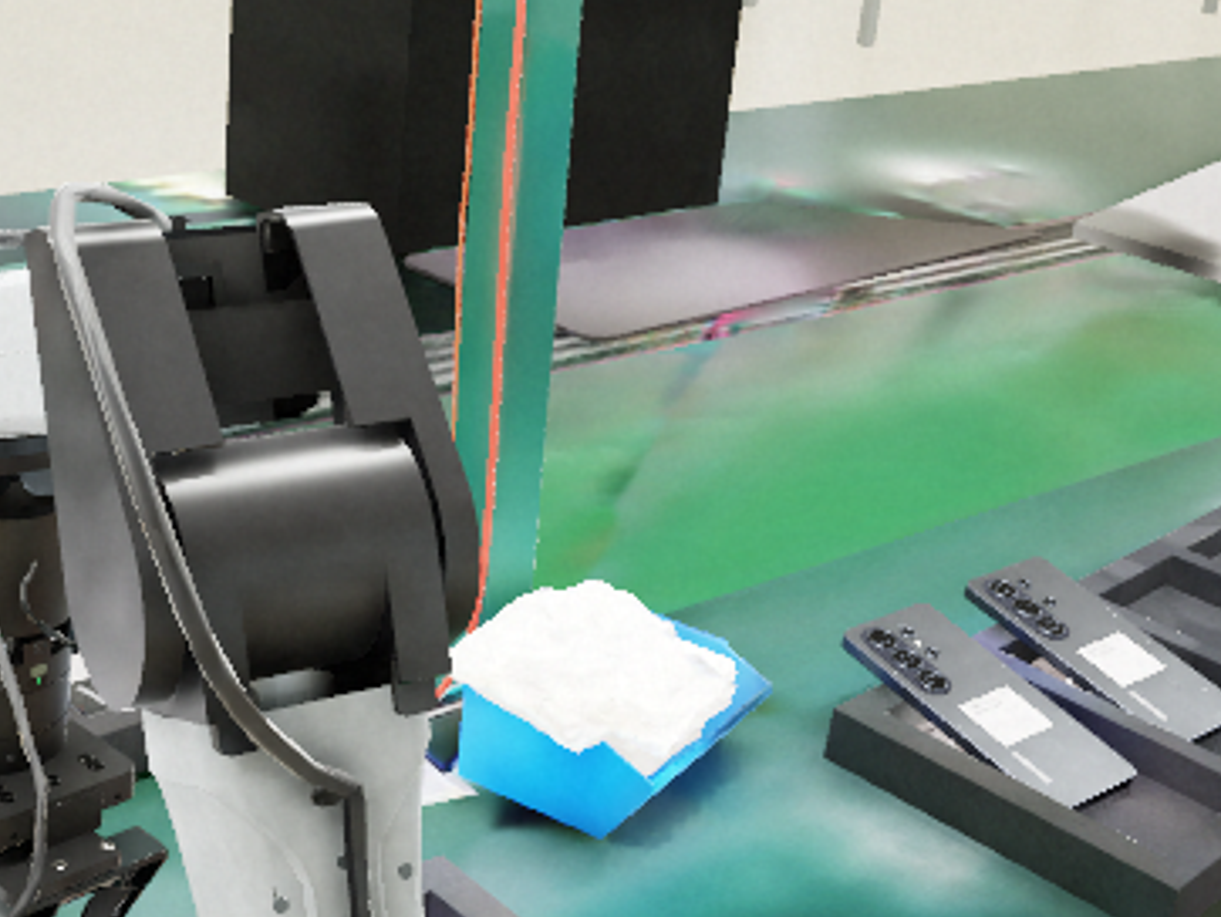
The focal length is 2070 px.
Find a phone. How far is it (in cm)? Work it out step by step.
Location: (1054, 625)
Opposite edges: (995, 572), (1213, 735)
Size in the image = sqrt((1213 - 995)^2 + (735 - 572)^2) = 272 px
Actual size ≈ 16.9 cm
Distance from the camera = focal length * actual size / size in the image = 2070 * 16.9 / 272 = 128.6 cm
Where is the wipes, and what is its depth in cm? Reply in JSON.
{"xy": [571, 659], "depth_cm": 111.9}
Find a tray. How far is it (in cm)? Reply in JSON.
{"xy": [1215, 584], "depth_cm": 139.1}
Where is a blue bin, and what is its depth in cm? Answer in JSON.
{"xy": [602, 777], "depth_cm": 106.7}
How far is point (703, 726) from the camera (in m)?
1.189
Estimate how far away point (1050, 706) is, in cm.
120.2
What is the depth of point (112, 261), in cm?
52.5
